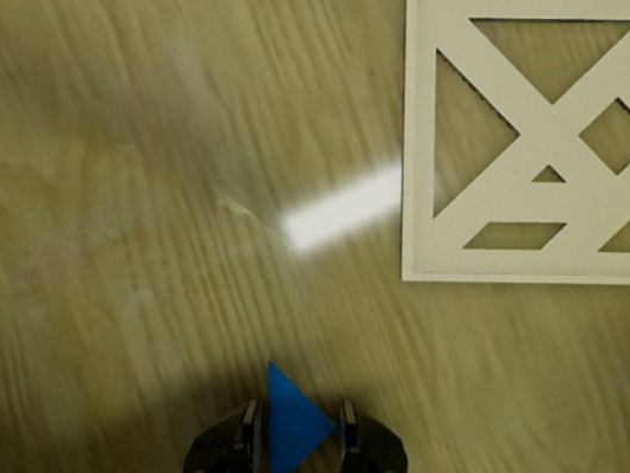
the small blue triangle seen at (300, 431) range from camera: 0.179 meters
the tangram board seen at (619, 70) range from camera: 0.177 meters
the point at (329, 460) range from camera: 0.181 meters
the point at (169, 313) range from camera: 0.181 meters
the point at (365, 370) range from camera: 0.181 meters
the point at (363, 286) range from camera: 0.181 meters
